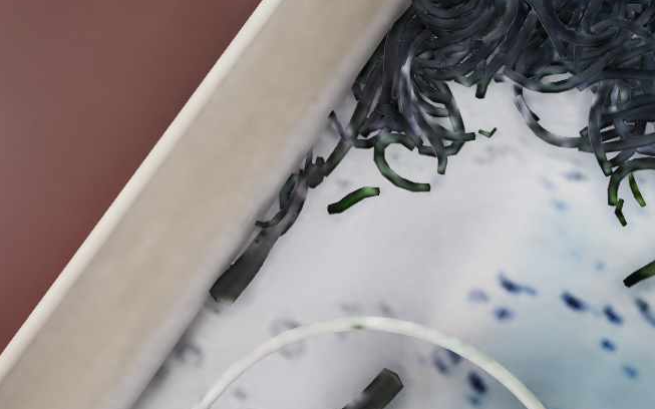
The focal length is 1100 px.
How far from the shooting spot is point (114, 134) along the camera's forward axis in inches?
6.87

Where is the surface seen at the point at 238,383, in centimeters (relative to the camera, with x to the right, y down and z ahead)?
(-1.3, 2.6, 16.0)

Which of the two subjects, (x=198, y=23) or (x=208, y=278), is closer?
(x=208, y=278)

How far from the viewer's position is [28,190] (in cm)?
17.2

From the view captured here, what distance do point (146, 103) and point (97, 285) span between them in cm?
6.3

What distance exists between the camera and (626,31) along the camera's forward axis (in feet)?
0.541

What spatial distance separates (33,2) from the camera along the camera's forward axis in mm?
181

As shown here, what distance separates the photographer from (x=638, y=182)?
0.547 feet

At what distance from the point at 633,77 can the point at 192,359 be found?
3.09 inches

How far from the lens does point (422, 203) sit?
0.166m

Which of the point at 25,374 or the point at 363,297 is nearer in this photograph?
the point at 25,374

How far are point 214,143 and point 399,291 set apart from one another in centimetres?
4.8

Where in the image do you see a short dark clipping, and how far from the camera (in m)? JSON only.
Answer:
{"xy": [379, 396], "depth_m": 0.157}

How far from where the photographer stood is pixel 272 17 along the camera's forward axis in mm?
120

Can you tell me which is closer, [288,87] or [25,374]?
[25,374]

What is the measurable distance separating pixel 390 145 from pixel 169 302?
44 mm

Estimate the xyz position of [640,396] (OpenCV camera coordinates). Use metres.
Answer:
(0.045, 0.028, 0.158)

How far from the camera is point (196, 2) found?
180mm
